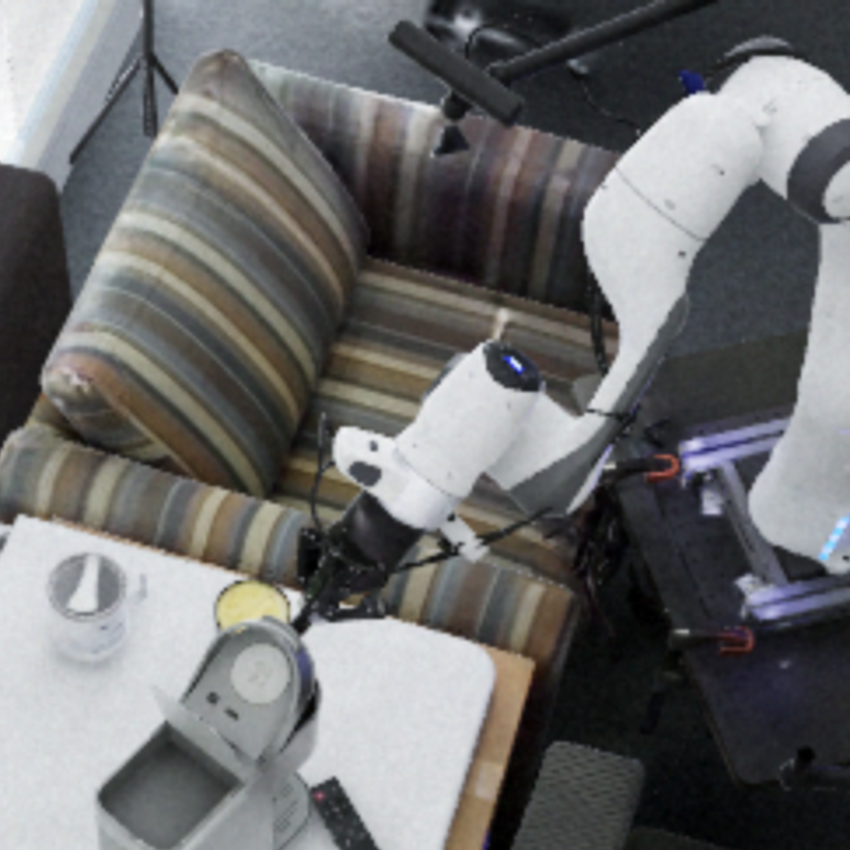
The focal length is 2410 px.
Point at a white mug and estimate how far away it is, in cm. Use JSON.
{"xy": [99, 648], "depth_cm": 278.5}
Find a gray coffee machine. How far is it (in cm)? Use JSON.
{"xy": [152, 830], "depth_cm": 242.3}
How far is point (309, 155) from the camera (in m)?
3.30
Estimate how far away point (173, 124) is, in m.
3.17
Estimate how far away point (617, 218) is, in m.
2.24
